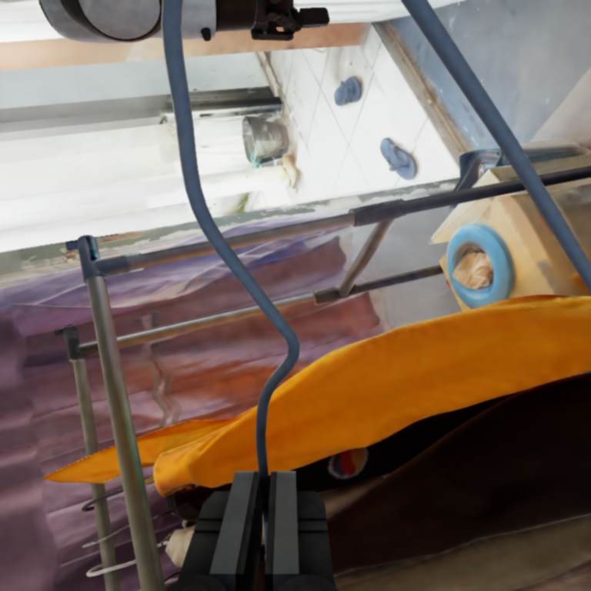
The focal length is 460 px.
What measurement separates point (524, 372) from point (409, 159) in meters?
1.357

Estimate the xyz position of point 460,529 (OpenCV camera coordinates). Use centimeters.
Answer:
(15.9, 22.4, 44.3)

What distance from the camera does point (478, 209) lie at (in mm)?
913

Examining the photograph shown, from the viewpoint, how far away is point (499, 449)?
1.547 feet

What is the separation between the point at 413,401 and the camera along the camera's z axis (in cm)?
48.9

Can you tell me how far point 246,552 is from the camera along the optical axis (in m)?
0.094

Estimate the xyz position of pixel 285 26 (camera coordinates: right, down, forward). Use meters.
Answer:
(-0.013, -0.345, 0.591)

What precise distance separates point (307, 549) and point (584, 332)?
522 mm

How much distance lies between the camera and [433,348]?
19.71 inches

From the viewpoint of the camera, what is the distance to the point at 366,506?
47.4 cm

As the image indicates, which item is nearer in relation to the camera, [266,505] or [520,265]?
[266,505]

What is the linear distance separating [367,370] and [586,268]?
1.389ft

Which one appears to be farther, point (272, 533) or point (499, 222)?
point (499, 222)

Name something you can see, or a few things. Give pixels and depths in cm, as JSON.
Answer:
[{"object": "clothes rack", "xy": [148, 576], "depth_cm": 42.4}, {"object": "bent wire", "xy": [178, 86], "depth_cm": 6.2}, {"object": "sandal", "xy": [399, 164], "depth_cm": 173.4}, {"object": "orange shirt", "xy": [344, 395], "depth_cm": 48.9}, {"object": "crumpled paper", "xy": [473, 270], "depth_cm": 86.2}]

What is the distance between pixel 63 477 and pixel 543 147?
112.4cm

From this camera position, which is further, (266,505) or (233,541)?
(266,505)

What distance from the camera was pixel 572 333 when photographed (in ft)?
1.679

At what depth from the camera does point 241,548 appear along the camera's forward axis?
0.095 m
